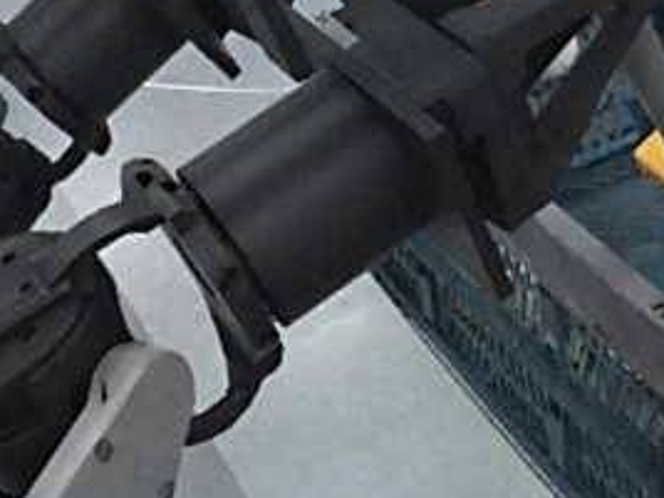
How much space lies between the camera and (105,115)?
619 mm

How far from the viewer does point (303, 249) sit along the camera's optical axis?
41.2 centimetres

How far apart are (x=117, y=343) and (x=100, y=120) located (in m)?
0.245

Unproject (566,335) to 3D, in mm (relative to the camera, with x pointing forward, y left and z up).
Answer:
(566, -90, -33)

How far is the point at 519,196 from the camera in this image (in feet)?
1.424

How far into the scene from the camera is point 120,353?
0.399 metres

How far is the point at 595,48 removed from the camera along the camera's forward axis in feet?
1.461

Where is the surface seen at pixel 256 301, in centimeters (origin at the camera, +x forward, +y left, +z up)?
(40.8, 2.1, -1.4)

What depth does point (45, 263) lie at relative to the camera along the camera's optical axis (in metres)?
0.395

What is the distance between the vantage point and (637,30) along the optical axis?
0.448m

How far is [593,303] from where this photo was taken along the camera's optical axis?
515 millimetres

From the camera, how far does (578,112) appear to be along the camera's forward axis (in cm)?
44.0

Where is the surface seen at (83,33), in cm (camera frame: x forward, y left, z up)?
(59.3, 10.0, 8.7)
